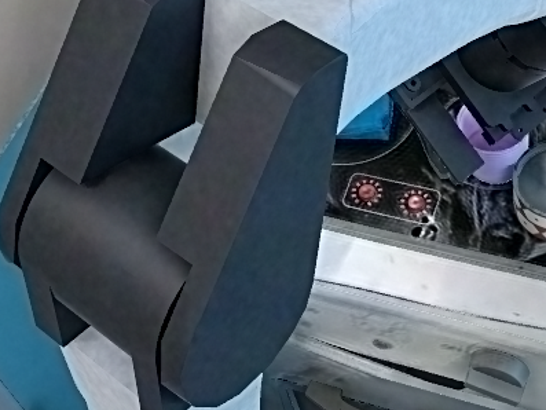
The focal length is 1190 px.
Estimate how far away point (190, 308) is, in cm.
35.7
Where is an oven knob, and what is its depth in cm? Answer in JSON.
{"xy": [498, 370], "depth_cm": 79.9}
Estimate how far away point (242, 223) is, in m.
0.352
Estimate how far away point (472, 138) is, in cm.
85.0
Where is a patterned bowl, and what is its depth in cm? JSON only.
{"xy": [543, 224], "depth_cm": 79.0}
